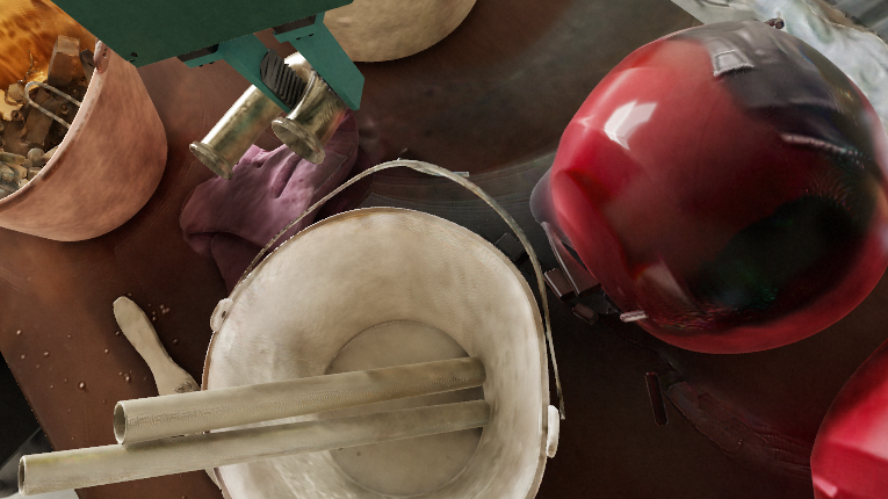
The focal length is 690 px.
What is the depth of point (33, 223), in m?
0.630
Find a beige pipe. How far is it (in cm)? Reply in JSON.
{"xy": [243, 402], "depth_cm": 45.6}
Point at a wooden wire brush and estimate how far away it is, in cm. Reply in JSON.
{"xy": [171, 383], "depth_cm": 64.7}
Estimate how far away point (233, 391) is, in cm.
45.9
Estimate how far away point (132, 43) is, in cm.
37.9
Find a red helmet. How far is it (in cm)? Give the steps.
Pixel: (735, 228)
Edge pixels: (621, 320), (837, 67)
Apparent size = sqrt((837 - 621)^2 + (320 - 67)^2) = 333 px
Real size: about 21.4 cm
Distance = focal length * real size / apparent size = 690 * 21.4 / 333 = 44.3 cm
